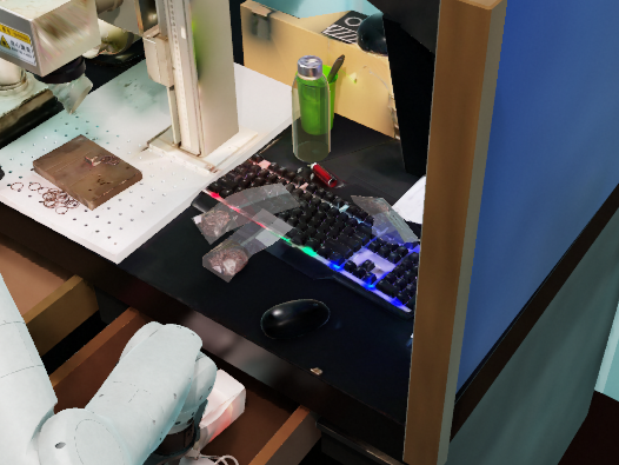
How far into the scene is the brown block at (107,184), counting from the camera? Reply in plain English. Its depth is about 1.57m.
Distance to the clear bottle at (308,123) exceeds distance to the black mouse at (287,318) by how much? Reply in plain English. Close to 0.26m.
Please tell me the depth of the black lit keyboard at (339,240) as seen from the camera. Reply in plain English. About 1.49m.
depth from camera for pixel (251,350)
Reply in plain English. The depth is 1.38m.
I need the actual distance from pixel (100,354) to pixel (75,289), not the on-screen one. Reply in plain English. approx 0.14m
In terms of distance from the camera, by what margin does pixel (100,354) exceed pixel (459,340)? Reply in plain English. Around 0.43m deeper.
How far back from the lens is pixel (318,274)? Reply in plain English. The camera is 1.45m from pixel (318,274).
